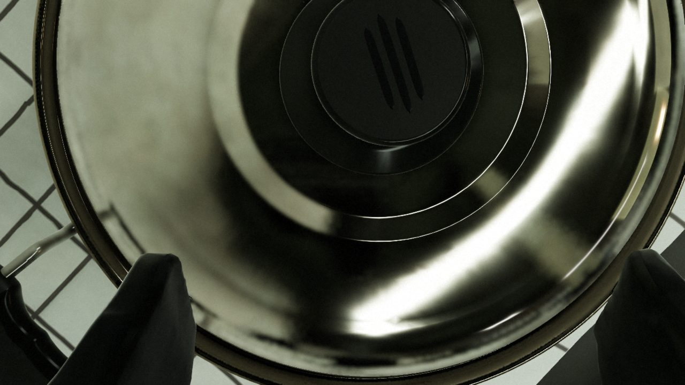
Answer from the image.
Estimate the camera's range to the spot at pixel (152, 128).
Answer:
18.2 cm
How much farther than the spot at pixel (60, 377) is the cooking pot @ (23, 347) from the camera?
Answer:
11.7 cm
Of the spot at pixel (13, 80) and the spot at pixel (576, 106), which is a longer way from the camera?
Answer:
the spot at pixel (13, 80)
More than 30 cm between the camera and the spot at pixel (67, 2)? Return a boolean.
Answer:
false
The spot at pixel (212, 235) — depth?
Answer:
18.7 cm
what is distance of the spot at pixel (177, 10) to the camera
Answer:
17.7 cm
Kindly provide the distance between the cooking pot @ (23, 347) and the spot at pixel (212, 235).
Answer:
7.2 cm
What's the distance between the spot at pixel (13, 80) and the spot at pixel (576, 106)?
Answer:
28.8 cm
